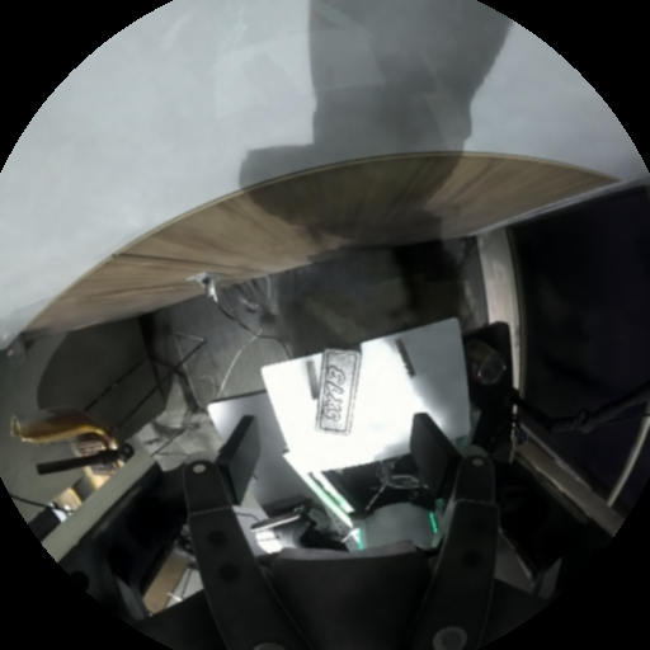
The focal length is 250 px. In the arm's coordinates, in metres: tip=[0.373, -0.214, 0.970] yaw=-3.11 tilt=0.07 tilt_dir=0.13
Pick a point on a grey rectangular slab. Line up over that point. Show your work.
Grey rectangular slab: pixel (333, 395)
Going straight down, the gripper lands at: (342, 304)
Offset right in the picture ~ -0.009 m
Offset up in the picture ~ -0.075 m
Picture right, in the arm's axes = (cos(yaw), sin(yaw)) = (cos(-3.11), sin(-3.11)) = (-1.000, -0.032)
Picture up, in the arm's axes = (-sin(yaw), cos(yaw)) = (0.032, -1.000)
Move = offset right * picture right + offset up * picture up = -0.009 * (-1.000, -0.032) + (-0.075) * (0.032, -1.000) = (0.007, 0.075) m
Goal = tip + move = (0.373, -0.214) + (0.007, 0.075) = (0.380, -0.139) m
Length of the move = sqrt(0.007**2 + 0.075**2) = 0.075 m
Already lined up (within 0.02 m)? 0.075 >= 0.02, so no
